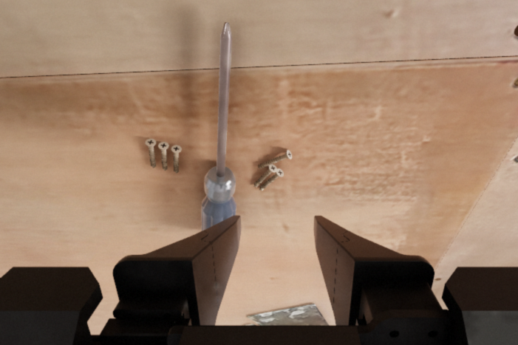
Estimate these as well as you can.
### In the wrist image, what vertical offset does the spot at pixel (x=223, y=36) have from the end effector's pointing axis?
Up: 10 centimeters.

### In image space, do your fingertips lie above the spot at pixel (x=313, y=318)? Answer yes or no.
Yes.

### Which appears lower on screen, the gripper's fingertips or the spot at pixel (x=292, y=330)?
The spot at pixel (x=292, y=330).

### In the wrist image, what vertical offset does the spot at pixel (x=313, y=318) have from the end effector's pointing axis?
Down: 28 centimeters.

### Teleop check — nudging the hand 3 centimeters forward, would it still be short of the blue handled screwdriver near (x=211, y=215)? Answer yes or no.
Yes.

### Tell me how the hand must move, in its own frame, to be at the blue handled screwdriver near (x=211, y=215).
Left: 5 centimeters, down: 3 centimeters, forward: 5 centimeters.

